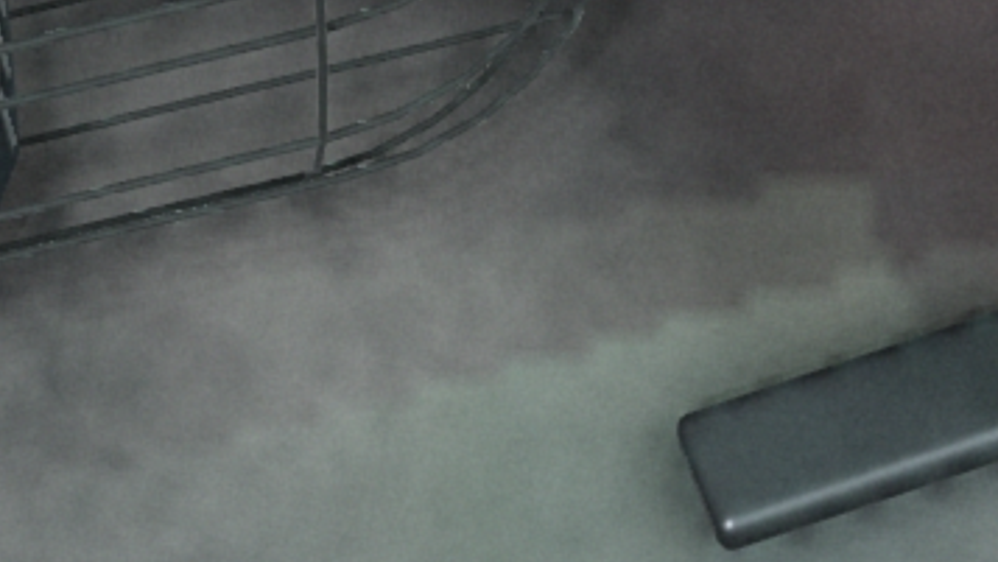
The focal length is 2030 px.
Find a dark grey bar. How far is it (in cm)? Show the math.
Location: (742, 454)
Endpoints: (874, 352), (920, 488)
Apparent size = sqrt((920 - 874)^2 + (488 - 352)^2) = 144 px
True size ≈ 1.5 cm
Distance = focal length * true size / apparent size = 2030 * 1.5 / 144 = 21.1 cm
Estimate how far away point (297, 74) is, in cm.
23.7
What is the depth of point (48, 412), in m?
0.223
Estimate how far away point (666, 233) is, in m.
0.225
